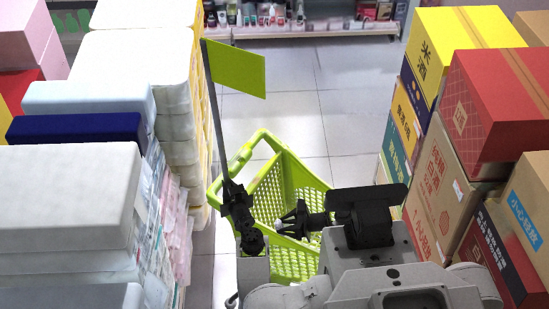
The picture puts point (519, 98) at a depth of 4.4 ft.
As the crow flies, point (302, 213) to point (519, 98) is 2.2 ft.
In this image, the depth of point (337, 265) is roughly 3.2 ft.
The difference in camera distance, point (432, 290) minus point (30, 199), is -1.2 ft.
